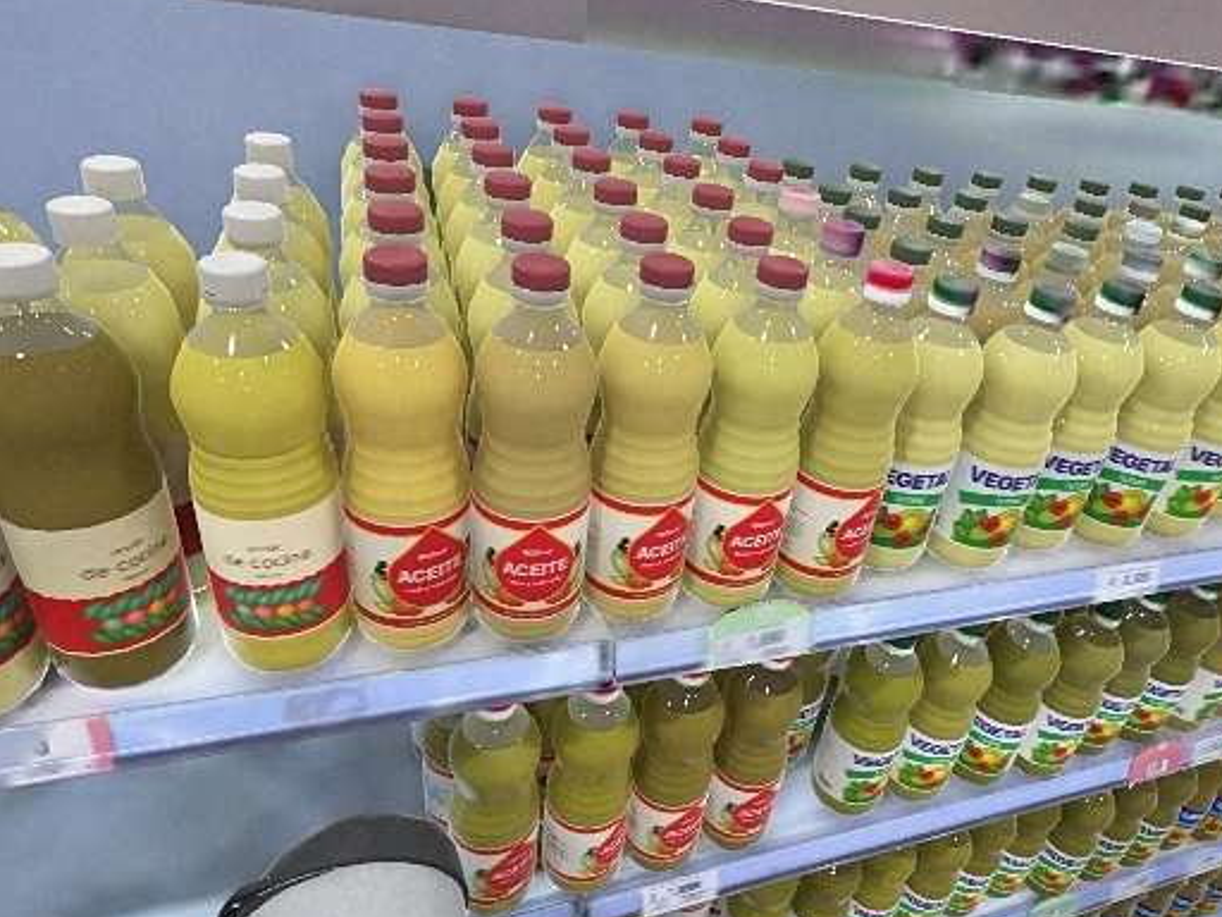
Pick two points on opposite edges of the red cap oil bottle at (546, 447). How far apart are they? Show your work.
Physical span ≈ 6.8 cm
Opposite edges: (477, 447), (586, 447)
Apparent span = 586 − 477 = 109 px
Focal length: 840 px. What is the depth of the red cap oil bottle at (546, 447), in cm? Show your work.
Depth = focal length × physical span ÷ apparent span = 840 × 6.8 ÷ 109 = 52.4 cm
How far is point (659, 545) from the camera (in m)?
0.590
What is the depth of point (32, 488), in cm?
43.0
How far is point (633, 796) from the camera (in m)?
0.795
